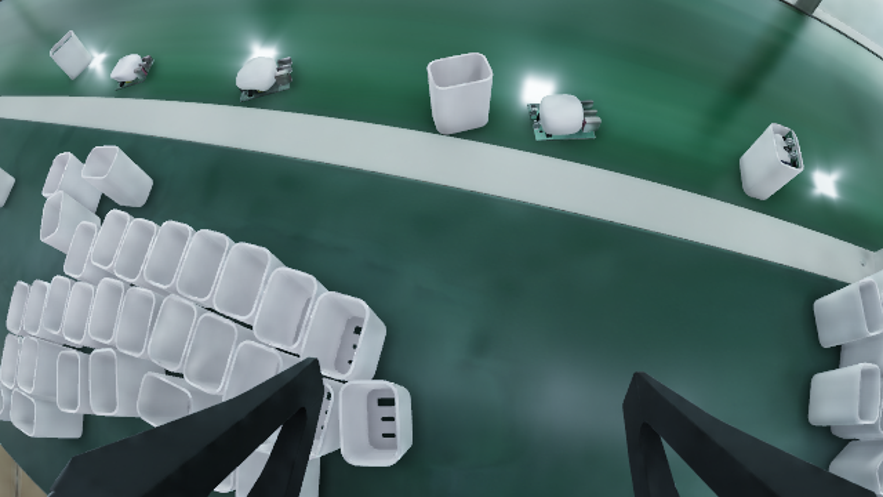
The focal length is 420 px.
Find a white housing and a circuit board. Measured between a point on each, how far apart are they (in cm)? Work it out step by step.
White housing: pixel (771, 156), depth ≈ 26.5 cm
Circuit board: pixel (551, 122), depth ≈ 30.1 cm
Difference across the image ≈ 17.5 cm
Depth difference = 30.1 - 26.5 = 3.6 cm
Distance = √(difference across the image² + depth difference²) = √(17.5² + 3.6²) = 17.9 cm
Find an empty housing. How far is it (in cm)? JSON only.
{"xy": [197, 280], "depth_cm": 22.6}
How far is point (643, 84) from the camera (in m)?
0.345
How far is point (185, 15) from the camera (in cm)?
38.6
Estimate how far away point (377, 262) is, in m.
0.272
